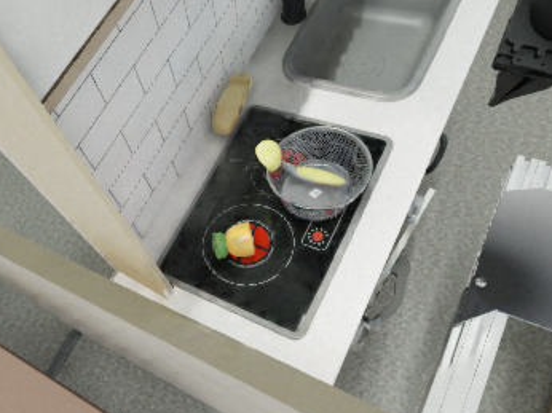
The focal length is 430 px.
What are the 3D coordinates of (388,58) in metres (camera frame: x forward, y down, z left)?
(0.744, -0.212, -0.150)

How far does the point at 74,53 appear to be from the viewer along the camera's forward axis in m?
0.256

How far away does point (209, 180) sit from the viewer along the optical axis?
55.8 cm

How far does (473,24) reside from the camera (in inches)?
26.51

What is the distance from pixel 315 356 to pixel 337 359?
0.072 feet

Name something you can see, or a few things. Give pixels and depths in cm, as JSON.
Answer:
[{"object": "yellow green spoon", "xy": [265, 147], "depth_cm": 48.2}, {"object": "silver wire mesh container", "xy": [313, 203], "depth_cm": 53.3}, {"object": "tan bread", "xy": [238, 93], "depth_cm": 60.7}]

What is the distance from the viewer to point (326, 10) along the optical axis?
734 millimetres

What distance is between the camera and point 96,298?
0.344m

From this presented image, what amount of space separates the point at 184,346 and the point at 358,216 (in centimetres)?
27.6

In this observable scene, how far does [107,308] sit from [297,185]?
0.286 metres

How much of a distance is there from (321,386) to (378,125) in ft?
1.244

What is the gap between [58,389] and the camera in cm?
42.1

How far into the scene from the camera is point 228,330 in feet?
1.504

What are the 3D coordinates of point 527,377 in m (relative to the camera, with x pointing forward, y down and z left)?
(1.079, 0.404, -0.543)

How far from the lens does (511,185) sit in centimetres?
53.9
